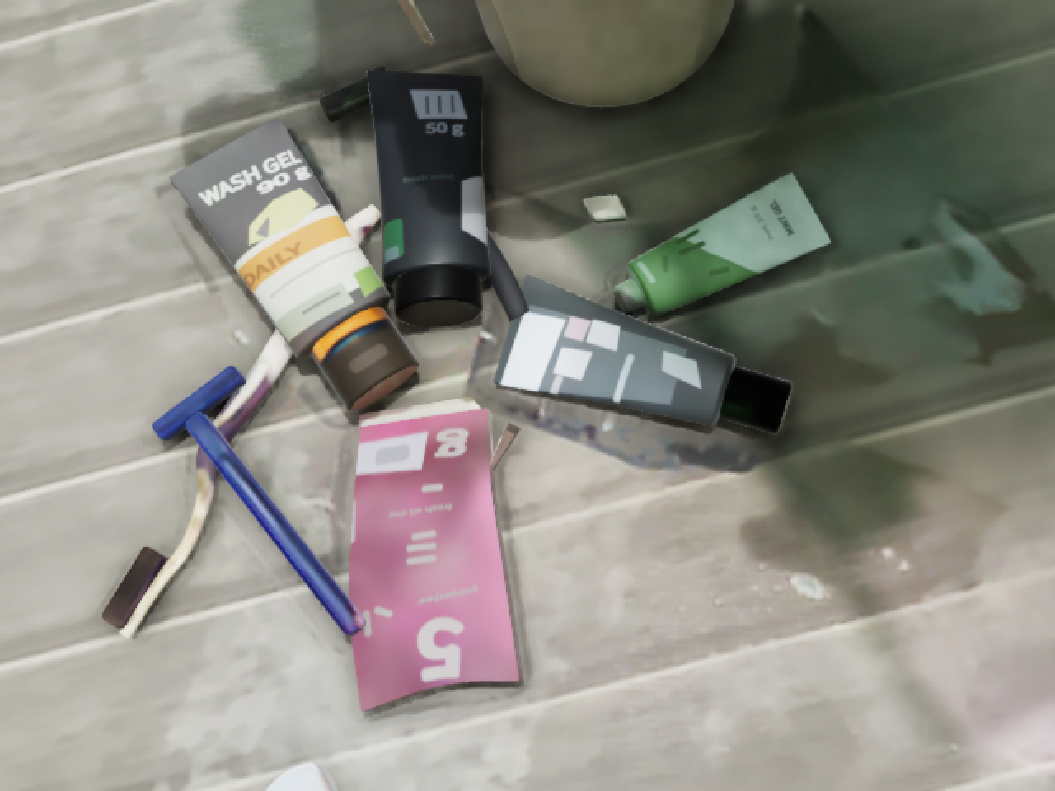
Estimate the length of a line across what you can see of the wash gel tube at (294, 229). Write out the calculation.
True span ≈ 4.4 cm
Edges: (235, 269), (332, 205)
Apparent span = √((332 - 235)² + (269 - 205)²) = 116 px
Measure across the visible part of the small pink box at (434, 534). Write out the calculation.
True span ≈ 10.8 cm
Edges: (433, 402), (437, 688)
Apparent span = √((437 - 433)² + (688 - 402)²) = 286 px
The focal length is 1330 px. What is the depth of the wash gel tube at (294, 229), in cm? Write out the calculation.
Depth = focal length · true span / apparent span = 1330 · 4.4 / 116 = 50.4 cm
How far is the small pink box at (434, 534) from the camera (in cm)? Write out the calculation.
Depth = focal length · true span / apparent span = 1330 · 10.8 / 286 = 50.2 cm
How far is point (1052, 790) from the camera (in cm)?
46.5
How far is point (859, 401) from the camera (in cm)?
50.0
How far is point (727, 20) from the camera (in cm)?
52.9
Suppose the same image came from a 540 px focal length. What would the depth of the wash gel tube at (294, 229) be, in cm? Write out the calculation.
Depth = focal length · true span / apparent span = 540 · 4.4 / 116 = 20.5 cm
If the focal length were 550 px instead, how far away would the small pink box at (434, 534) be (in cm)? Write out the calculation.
Depth = focal length · true span / apparent span = 550 · 10.8 / 286 = 20.8 cm
